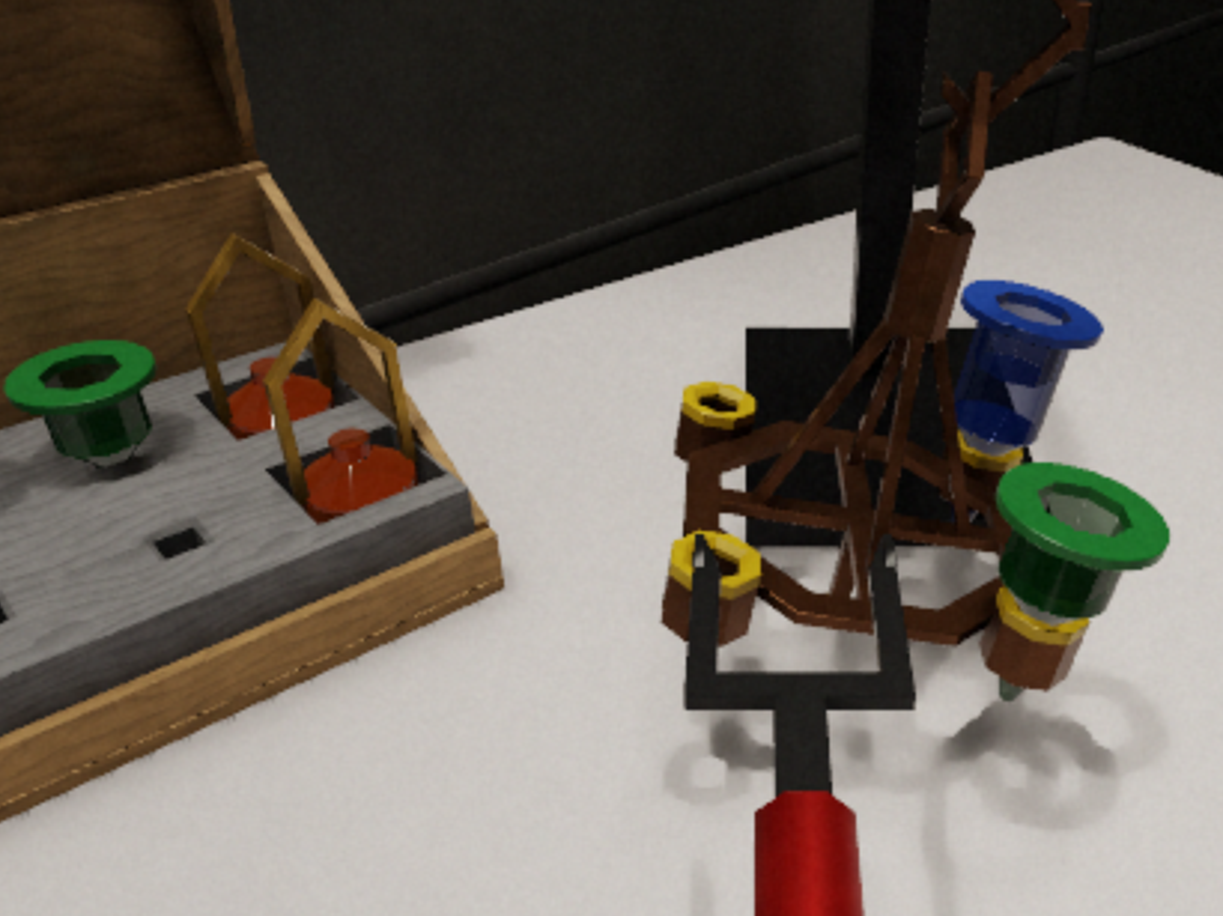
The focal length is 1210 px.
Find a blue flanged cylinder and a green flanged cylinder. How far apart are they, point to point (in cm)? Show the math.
Blue flanged cylinder: pixel (991, 377), depth ≈ 36.8 cm
Green flanged cylinder: pixel (1045, 577), depth ≈ 30.0 cm
Gap across the image ≈ 5.9 cm
Depth gap = 36.8 − 30.0 = 6.8 cm
Straight-line distance = √(gap across the image² + depth gap²) = √(5.9² + 6.8²) = 9.0 cm
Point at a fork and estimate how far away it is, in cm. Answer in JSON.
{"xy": [791, 866], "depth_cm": 18.8}
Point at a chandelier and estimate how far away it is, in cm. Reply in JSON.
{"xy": [926, 314], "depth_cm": 31.2}
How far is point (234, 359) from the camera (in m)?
0.461
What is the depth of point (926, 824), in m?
0.337
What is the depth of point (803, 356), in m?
0.528
